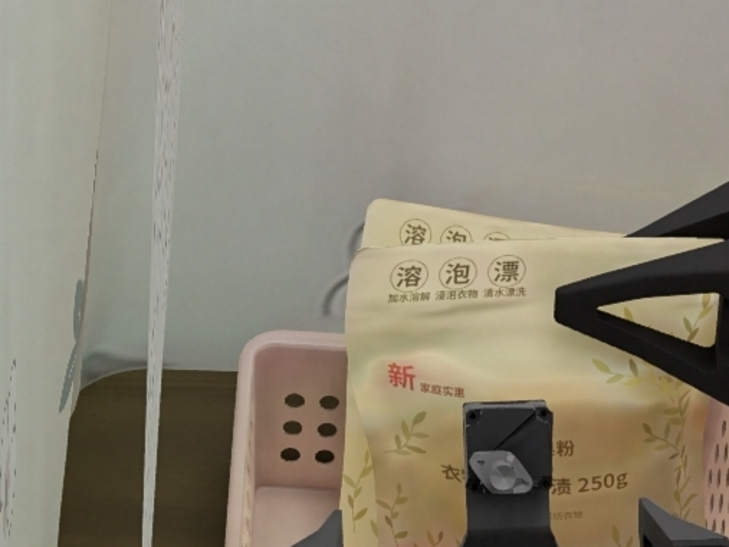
[request] What is the depth value of the surface at (x=562, y=422)? Roughly is fine.
[reply] 1.3m
[request] Does the surface at (x=690, y=487) sit beyond the 2.5m mark from the camera?
[reply] nope
[request] Let me know the depth of the surface at (x=413, y=435). Roughly is fine.
[reply] 1.3m
[request] If I'm looking through this camera, how far away is the surface at (x=357, y=363)? Roughly is fine.
[reply] 1.3m
[request] Which has more distance from the camera: the surface at (x=283, y=389) or the surface at (x=541, y=514)?
[reply] the surface at (x=283, y=389)
[request] Compute the depth of the surface at (x=440, y=216) in camera coordinates. Roughly is fine.
[reply] 1.5m
